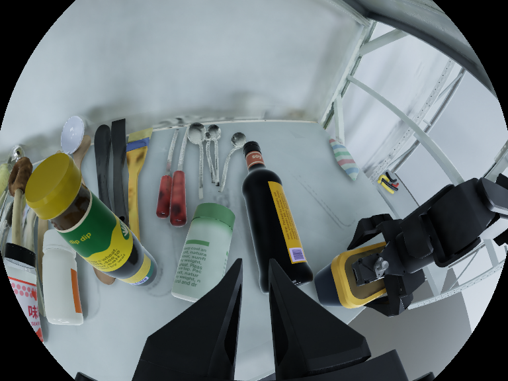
The steel spoon at column 237, row 137 lies roughly 0.323 metres from the fingertips.
In tool coordinates, the vertical delta from the gripper's pointing axis to the black spatula at column 121, row 144 is 0.064 metres up.
Centering the tool tip on the black spatula at column 121, row 144 calls for a sideways translation of 0.268 metres left.
The dark soy sauce bottle at column 273, row 230 has a depth from the camera of 0.202 metres.
For the fingertips to be even with the point at column 389, row 299, the arm must advance 0.007 metres.
Measured left/right from the fingertips, the dark soy sauce bottle at column 273, row 230 sits 0.021 metres right.
